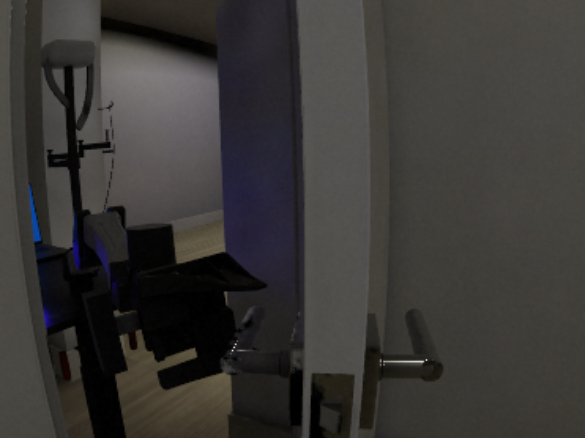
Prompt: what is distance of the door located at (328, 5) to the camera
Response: 220 mm.

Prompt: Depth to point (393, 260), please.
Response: 1264 mm.

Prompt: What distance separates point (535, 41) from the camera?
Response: 1003 mm.

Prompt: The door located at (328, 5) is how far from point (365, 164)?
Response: 85 mm.

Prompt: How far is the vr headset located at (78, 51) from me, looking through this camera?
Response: 1316 mm.

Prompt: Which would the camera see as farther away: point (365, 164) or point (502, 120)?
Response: Point (502, 120).

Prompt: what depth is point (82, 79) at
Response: 1957 mm.

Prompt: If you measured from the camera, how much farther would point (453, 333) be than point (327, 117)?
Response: 982 mm.

